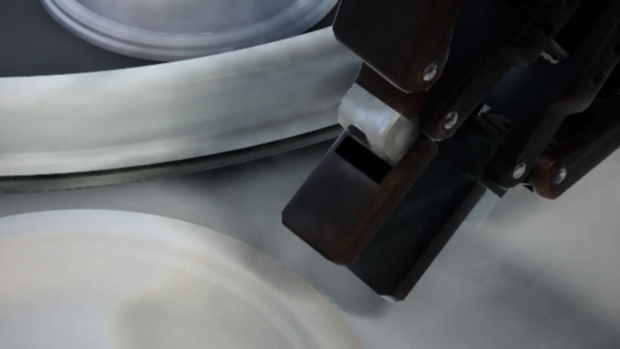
the spot at pixel x=112, y=41 range from camera (cm): 59.0
3D distance between the spot at pixel x=332, y=326 and the spot at pixel x=108, y=230 (cm): 6.7
front-most of the spot at pixel x=321, y=135, the spot at pixel x=500, y=46: spot at pixel x=500, y=46
the spot at pixel x=332, y=326 distance to camera (cm): 52.3
spatial distance the spot at pixel x=223, y=224 to the spot at pixel x=92, y=330 (cm): 5.2
the spot at pixel x=108, y=230 depth (from camera) (cm): 54.9
